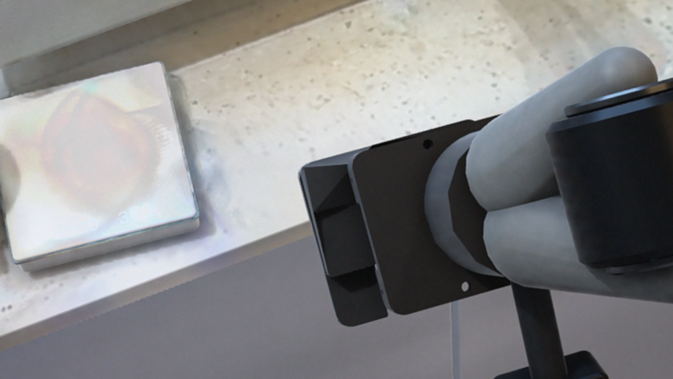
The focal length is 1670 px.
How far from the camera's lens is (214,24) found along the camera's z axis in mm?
1142

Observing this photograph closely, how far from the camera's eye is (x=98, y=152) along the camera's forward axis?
1078mm

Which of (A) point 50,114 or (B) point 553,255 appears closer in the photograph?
(B) point 553,255

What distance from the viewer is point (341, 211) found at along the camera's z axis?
26.04 inches

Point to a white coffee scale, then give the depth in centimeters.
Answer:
(112, 163), 107.4 centimeters

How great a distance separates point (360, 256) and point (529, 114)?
12.1 cm

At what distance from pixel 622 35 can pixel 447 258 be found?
1.672 feet

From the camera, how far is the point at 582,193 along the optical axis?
540 mm

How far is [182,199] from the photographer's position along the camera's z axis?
3.473 feet

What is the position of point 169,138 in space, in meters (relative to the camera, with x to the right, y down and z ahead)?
(-0.108, -0.033, 1.079)

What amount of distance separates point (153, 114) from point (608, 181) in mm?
595

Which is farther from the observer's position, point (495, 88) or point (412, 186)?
point (495, 88)

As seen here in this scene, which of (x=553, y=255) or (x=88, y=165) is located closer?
(x=553, y=255)

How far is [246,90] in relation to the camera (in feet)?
3.663

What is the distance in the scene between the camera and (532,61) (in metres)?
1.111

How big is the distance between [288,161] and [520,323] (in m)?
0.474

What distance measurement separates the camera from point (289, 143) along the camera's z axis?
1.096 meters

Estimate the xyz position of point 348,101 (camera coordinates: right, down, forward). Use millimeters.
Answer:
(8, -58, 1107)
